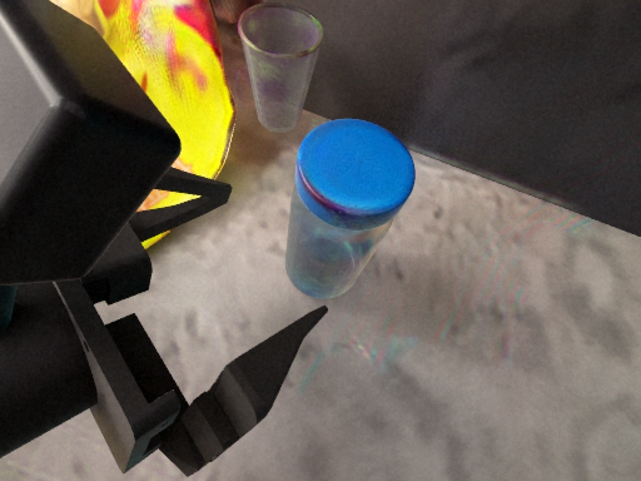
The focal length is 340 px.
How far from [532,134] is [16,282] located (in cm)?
35.7

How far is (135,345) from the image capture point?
145mm

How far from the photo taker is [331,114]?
350 mm

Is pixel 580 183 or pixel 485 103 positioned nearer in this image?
pixel 485 103

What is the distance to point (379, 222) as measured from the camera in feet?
0.53

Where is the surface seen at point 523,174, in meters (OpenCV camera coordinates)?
(0.199, -0.064, 0.331)

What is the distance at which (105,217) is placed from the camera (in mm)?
65

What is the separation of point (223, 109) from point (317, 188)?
13.8 centimetres

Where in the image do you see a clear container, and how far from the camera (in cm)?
(273,69), 26.2 cm

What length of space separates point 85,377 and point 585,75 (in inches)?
14.08

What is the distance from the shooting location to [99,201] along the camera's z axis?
0.199ft

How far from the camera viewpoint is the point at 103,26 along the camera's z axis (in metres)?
0.32

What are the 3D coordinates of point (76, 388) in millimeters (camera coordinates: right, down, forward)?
(-76, 46, 106)

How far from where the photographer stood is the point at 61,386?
10.2 centimetres

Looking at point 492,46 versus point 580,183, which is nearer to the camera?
point 492,46

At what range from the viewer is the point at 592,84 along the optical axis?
0.26 metres

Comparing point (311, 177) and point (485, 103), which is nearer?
point (311, 177)

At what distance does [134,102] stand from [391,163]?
0.13 metres
